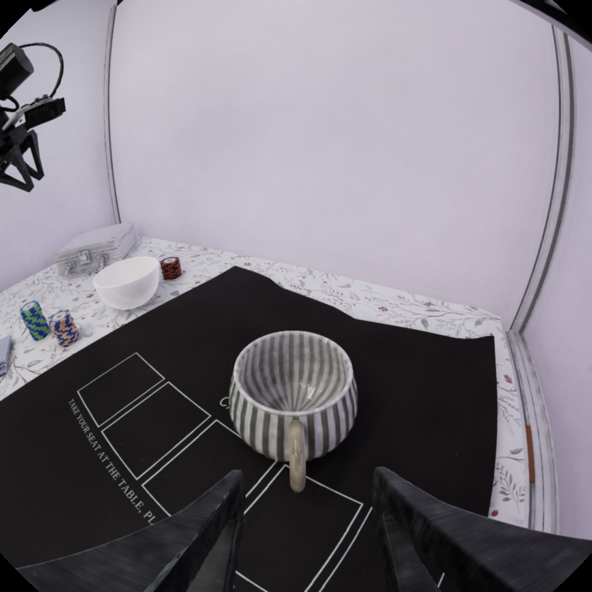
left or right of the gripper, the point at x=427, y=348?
right

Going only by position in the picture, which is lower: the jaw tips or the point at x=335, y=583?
the point at x=335, y=583

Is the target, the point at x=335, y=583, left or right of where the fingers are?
right

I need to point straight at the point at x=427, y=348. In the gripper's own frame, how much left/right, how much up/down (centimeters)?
right 16.2; down 2.7

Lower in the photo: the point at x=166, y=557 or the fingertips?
the point at x=166, y=557

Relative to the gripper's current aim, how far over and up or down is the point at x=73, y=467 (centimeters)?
left 20.8; down 10.0

